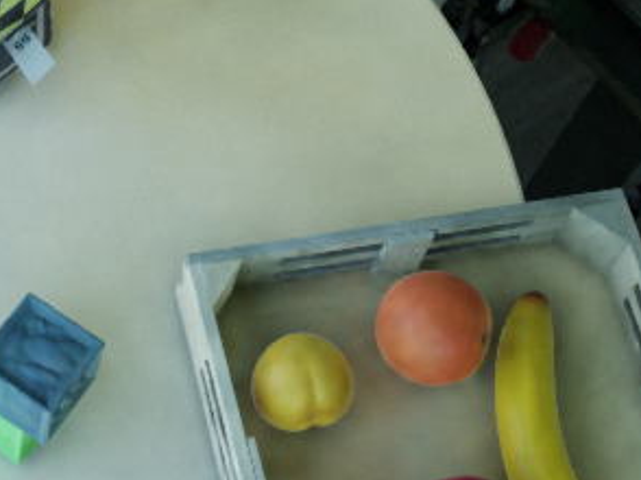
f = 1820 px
the orange fruit est. width = 7.3 cm
Euclidean the orange fruit at [424, 332]–the yellow banana at [539, 433] = 9.4 cm
